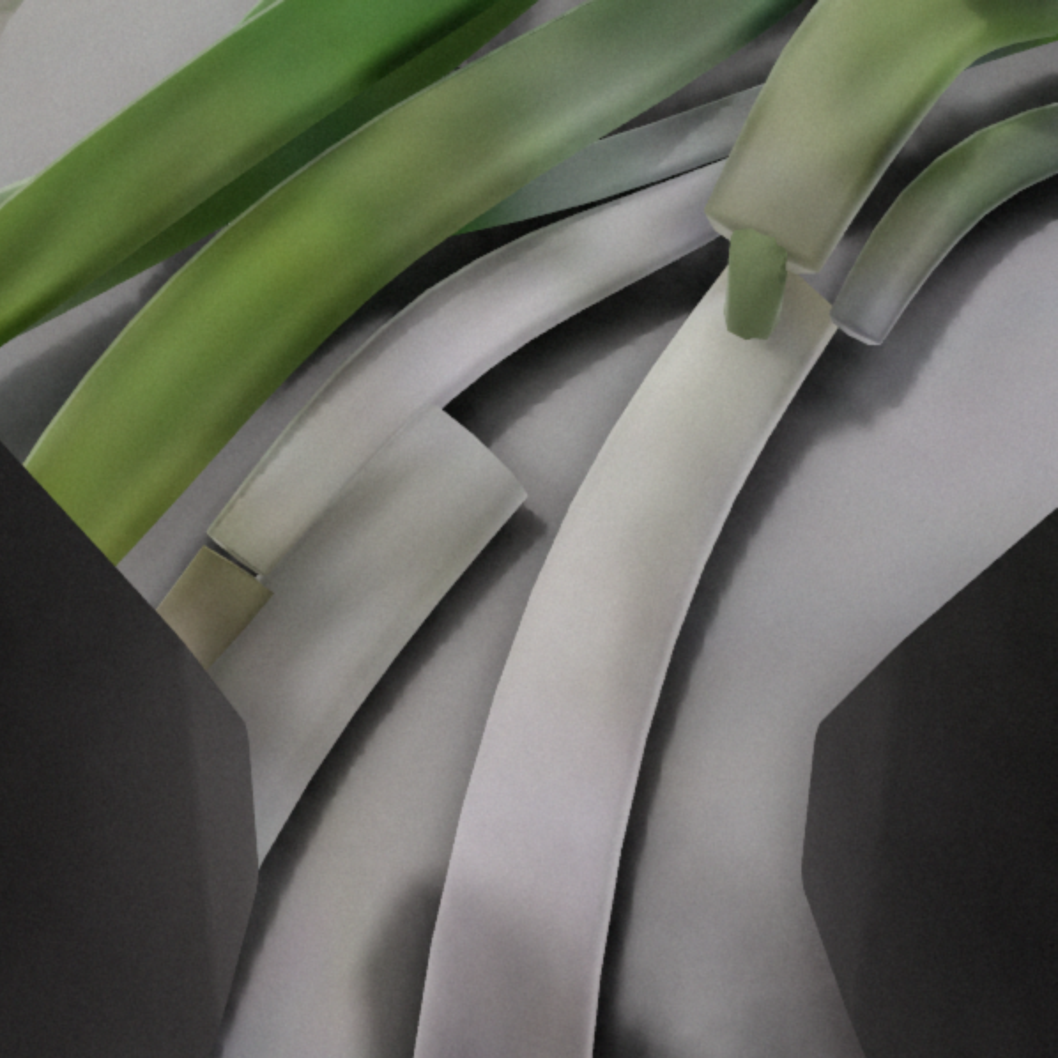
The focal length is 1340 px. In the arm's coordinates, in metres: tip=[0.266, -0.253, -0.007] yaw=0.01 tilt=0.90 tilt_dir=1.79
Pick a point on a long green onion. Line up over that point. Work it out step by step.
Long green onion: at (866, 61)
Where the gripper would land: (561, 839)
Offset right in the picture ≈ 0.028 m
Offset up in the picture ≈ 0.052 m
Picture right, in the arm's axes = (cos(yaw), sin(yaw)) = (cos(0.01), sin(0.01)) = (1.000, 0.010)
Picture up, in the arm's axes = (-sin(yaw), cos(yaw)) = (-0.010, 1.000)
Move = offset right × picture right + offset up × picture up = 0.028 × (1.000, 0.010) + 0.052 × (-0.010, 1.000) = (0.027, 0.052) m
Goal = tip + move = (0.266, -0.253) + (0.027, 0.052) = (0.293, -0.201) m
Distance to move = √(0.027² + 0.052²) = 0.059 m
Lined up to begin with (within 0.02 m)? 0.059 ≥ 0.02, so no
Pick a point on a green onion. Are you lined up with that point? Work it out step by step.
Green onion: at (444, 158)
Where the gripper would land: (561, 839)
Offset right in the picture ≈ -0.005 m
Offset up in the picture ≈ 0.054 m
Picture right, in the arm's axes = (cos(yaw), sin(yaw)) = (cos(0.01), sin(0.01)) = (1.000, 0.010)
Picture up, in the arm's axes = (-sin(yaw), cos(yaw)) = (-0.010, 1.000)
Move = offset right × picture right + offset up × picture up = -0.005 × (1.000, 0.010) + 0.054 × (-0.010, 1.000) = (-0.006, 0.054) m
Goal = tip + move = (0.266, -0.253) + (-0.006, 0.054) = (0.260, -0.199) m
Distance to move = √((-0.006)² + 0.054²) = 0.054 m
Lined up (within 0.02 m)? 0.054 ≥ 0.02, so no
